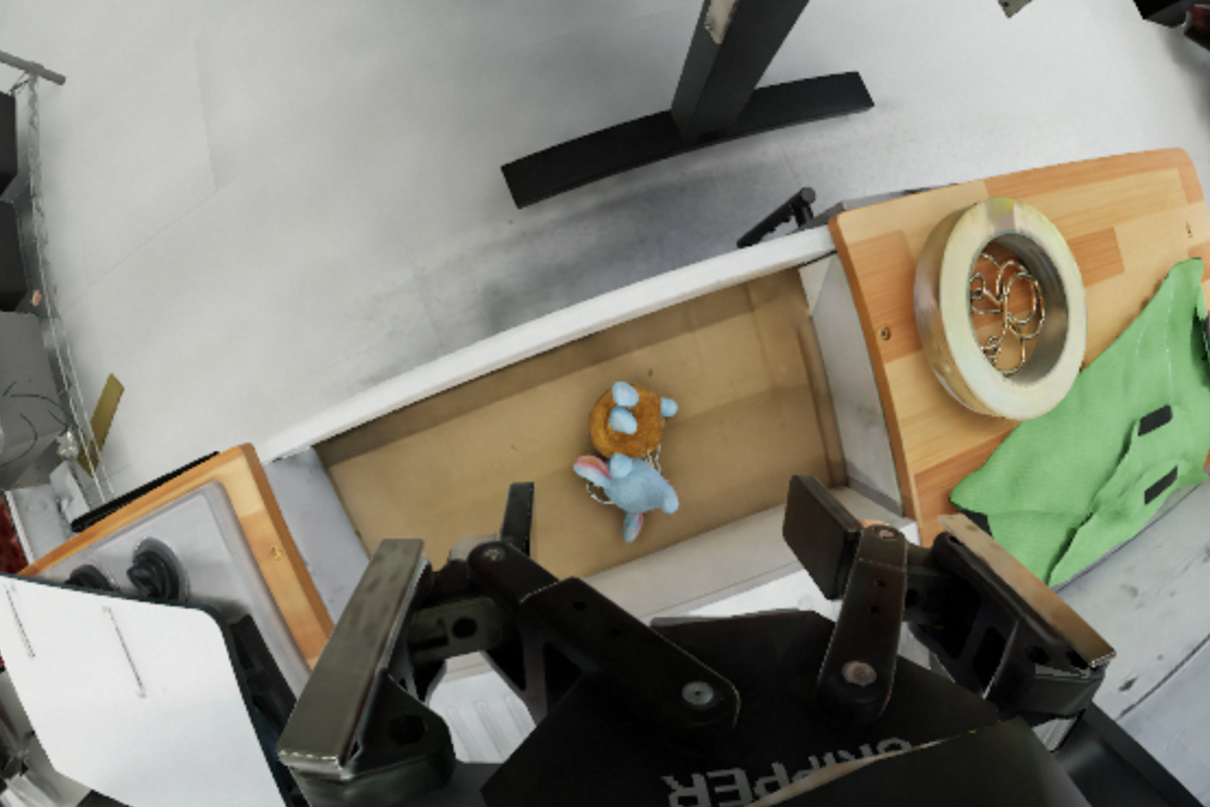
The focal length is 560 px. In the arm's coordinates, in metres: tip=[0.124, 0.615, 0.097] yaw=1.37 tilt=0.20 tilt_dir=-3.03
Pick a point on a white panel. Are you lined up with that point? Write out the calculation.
White panel: at (136, 696)
Going straight down, the gripper lands at: (632, 431)
Error right in the image ~ -0.305 m
Error up in the image ~ -0.143 m
Image right, in the arm's axes = (cos(yaw), sin(yaw)) = (cos(1.37), sin(1.37)) = (0.199, 0.980)
Image up, in the arm's axes = (-sin(yaw), cos(yaw)) = (-0.980, 0.199)
Move = error right * image right + error up * image up = -0.305 * (0.199, 0.980) + (-0.143) * (-0.980, 0.199) = (0.079, -0.327) m
Target = tip + move = (0.124, 0.615) + (0.079, -0.327) = (0.203, 0.288) m
Distance to move = sqrt(0.079**2 + (-0.327)**2) = 0.336 m
Lined up (within 0.02 m)? 0.336 >= 0.02, so no
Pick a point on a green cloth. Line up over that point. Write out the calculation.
Green cloth: at (1154, 408)
Going straight down, the gripper lands at: (632, 431)
Error right in the image ~ 0.367 m
Error up in the image ~ 0.026 m
Image right, in the arm's axes = (cos(yaw), sin(yaw)) = (cos(1.37), sin(1.37)) = (0.199, 0.980)
Image up, in the arm's axes = (-sin(yaw), cos(yaw)) = (-0.980, 0.199)
Move = error right * image right + error up * image up = 0.367 * (0.199, 0.980) + 0.026 * (-0.980, 0.199) = (0.048, 0.365) m
Target = tip + move = (0.124, 0.615) + (0.048, 0.365) = (0.172, 0.980) m
Distance to move = sqrt(0.048**2 + 0.365**2) = 0.368 m
Lined up already (within 0.02 m)? 0.368 >= 0.02, so no
